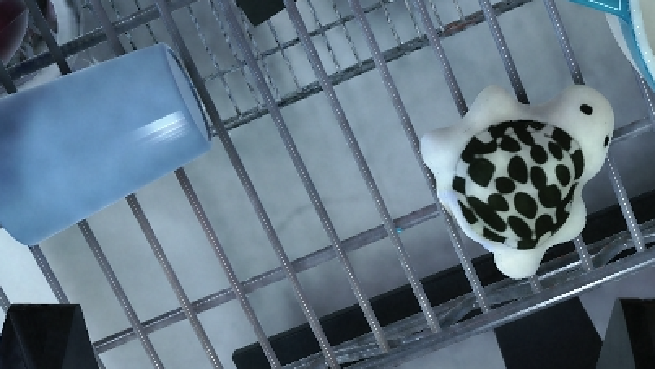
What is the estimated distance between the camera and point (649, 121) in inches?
14.47

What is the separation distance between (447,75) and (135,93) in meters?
0.106

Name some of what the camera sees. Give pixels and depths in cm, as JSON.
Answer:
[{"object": "light blue cup", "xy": [36, 153], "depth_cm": 32.3}]

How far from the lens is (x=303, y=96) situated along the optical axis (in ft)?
3.149

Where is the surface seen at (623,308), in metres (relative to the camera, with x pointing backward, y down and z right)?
(-0.113, 0.013, 0.032)

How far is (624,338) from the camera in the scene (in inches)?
4.43

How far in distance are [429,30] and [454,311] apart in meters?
0.110

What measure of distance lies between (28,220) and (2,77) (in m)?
0.060

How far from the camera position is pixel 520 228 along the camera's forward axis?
35.0 centimetres

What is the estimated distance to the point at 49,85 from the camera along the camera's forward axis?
0.335 meters

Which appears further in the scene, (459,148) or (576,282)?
(576,282)

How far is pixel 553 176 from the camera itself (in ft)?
1.129

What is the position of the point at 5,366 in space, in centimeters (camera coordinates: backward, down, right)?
(-11.0, 1.9, -3.3)

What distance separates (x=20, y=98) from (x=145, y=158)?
0.145 feet

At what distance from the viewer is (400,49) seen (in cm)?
94.9

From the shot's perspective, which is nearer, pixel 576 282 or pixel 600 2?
pixel 600 2

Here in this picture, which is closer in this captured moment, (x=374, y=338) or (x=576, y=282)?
(x=576, y=282)

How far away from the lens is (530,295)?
1.256 feet
